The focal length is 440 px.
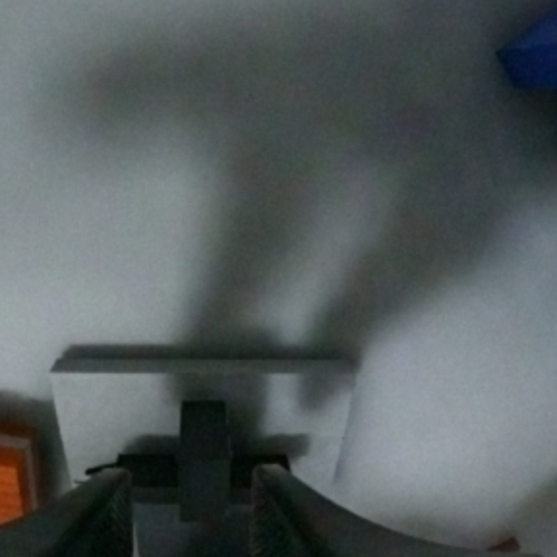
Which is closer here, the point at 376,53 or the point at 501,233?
the point at 376,53

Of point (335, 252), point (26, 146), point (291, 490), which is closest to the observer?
point (291, 490)

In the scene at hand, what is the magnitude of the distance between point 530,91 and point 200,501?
0.477ft

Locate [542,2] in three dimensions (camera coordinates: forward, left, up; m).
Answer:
(0.103, -0.084, 0.086)

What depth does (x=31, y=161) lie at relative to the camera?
3.72 inches

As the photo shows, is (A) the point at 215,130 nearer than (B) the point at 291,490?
No

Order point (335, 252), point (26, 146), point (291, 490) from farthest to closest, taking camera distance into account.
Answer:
point (335, 252) > point (26, 146) > point (291, 490)

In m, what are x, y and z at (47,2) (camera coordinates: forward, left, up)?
(0.083, 0.051, 0.071)

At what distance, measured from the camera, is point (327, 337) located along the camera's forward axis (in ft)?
0.403

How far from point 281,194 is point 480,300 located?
0.070 m

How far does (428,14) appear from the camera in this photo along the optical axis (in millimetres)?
100

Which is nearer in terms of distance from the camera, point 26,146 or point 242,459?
point 26,146

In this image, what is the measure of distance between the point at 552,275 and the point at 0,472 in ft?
0.597

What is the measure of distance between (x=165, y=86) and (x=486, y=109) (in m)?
0.085

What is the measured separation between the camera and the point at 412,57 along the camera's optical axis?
0.103 metres

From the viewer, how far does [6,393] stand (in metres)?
0.111

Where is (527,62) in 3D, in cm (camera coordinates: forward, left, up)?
(9.6, -6.7, 5.8)

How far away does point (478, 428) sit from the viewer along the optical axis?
5.70 inches

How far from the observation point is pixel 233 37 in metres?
0.095

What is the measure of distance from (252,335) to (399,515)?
0.101m

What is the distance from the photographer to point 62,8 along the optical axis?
85mm

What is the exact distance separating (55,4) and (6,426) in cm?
12.2

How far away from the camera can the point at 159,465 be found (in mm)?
111
